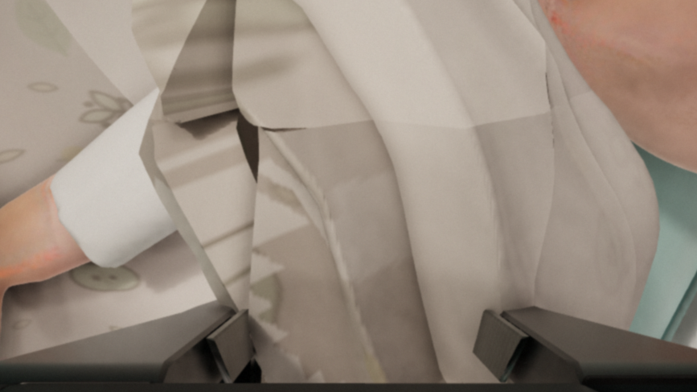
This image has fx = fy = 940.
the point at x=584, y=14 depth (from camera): 288 millimeters.
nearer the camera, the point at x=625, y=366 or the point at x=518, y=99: The point at x=625, y=366.
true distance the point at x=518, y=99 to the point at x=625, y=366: 45 millimeters.
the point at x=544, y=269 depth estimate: 153 millimeters.
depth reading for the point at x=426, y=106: 130 millimeters.
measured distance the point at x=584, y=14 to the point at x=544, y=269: 155 millimeters.
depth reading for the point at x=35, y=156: 323 millimeters.
